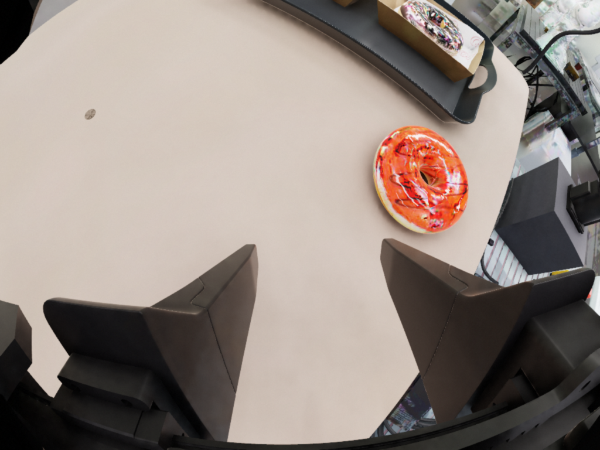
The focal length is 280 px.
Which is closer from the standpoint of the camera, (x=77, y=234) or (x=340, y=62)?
(x=77, y=234)

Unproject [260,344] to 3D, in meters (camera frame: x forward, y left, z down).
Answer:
(0.173, 0.026, 0.080)

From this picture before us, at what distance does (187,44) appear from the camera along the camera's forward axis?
21.6cm

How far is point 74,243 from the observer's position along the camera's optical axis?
6.21 inches

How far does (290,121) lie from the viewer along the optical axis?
217 millimetres

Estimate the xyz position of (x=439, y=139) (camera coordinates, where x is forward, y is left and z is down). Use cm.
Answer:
(21.0, -11.9, -7.3)

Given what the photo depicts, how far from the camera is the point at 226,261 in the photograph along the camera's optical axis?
0.293ft

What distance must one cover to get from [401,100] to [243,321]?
260mm

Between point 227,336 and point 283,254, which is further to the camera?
point 283,254

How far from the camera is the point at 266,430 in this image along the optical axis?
0.520ft

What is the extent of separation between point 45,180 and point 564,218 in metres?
0.640

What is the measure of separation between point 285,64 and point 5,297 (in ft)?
1.068

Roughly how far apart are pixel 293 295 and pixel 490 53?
0.449 m

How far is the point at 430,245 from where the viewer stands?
22.0cm

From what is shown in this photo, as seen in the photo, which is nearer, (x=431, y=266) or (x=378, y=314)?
(x=431, y=266)

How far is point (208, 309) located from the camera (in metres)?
0.061

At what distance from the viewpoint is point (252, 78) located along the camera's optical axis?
0.220 m
